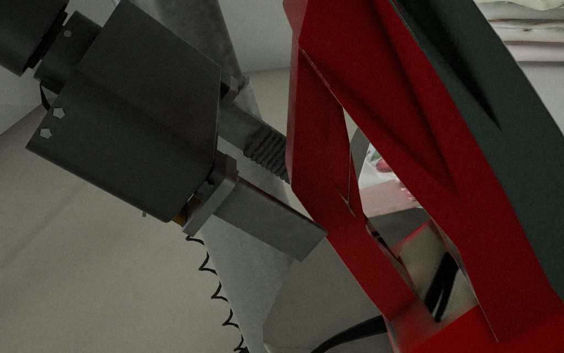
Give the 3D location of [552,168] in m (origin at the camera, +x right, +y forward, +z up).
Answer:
(0.138, 0.329, 0.004)

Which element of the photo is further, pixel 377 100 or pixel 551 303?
pixel 551 303

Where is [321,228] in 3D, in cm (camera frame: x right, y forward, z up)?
(2.1, 34.5, -2.8)

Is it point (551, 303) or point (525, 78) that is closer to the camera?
point (525, 78)

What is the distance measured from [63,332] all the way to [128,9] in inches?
72.57

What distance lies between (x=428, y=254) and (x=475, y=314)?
6.0 centimetres

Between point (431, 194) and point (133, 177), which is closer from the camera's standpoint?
point (133, 177)

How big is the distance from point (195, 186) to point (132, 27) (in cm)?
11.4

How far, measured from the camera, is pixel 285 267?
1.192m

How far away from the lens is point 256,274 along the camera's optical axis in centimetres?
117.5

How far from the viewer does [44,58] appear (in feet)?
1.037

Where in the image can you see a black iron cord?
(365, 326)

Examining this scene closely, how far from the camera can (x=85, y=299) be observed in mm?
2142

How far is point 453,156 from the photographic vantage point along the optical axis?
321 mm

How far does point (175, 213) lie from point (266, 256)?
0.869 metres

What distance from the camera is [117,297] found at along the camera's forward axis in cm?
210.2

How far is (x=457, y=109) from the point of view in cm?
30.8

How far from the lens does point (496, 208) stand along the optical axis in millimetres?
338
